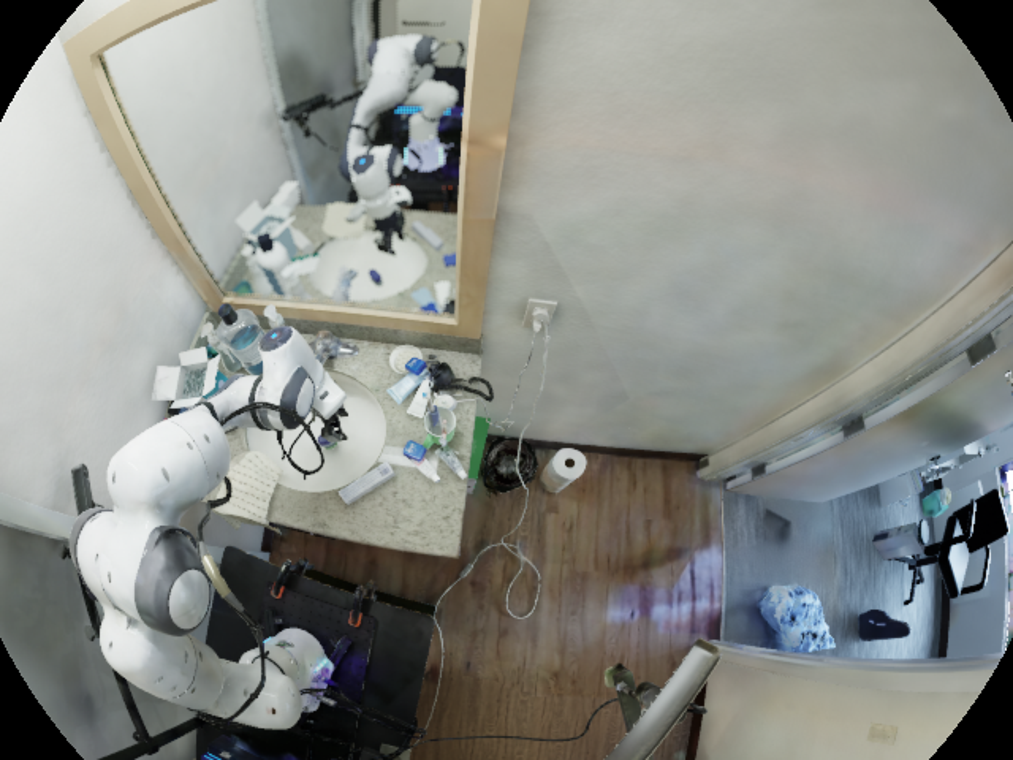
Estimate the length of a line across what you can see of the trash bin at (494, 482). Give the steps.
Physical span ≈ 24.3 cm
Opposite edges: (481, 471), (536, 457)
Apparent span = √((536 − 481)² + (471 − 457)²) = 57 px
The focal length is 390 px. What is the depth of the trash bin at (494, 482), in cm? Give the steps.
Distance from the camera = focal length × physical span ÷ apparent span = 390 × 24.3 ÷ 57 = 166.3 cm
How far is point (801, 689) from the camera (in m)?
0.81
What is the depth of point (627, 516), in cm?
178.7
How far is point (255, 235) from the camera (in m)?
0.71
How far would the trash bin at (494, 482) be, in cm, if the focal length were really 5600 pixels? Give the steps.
Distance from the camera = focal length × physical span ÷ apparent span = 5600 × 24.3 ÷ 57 = 2387.4 cm
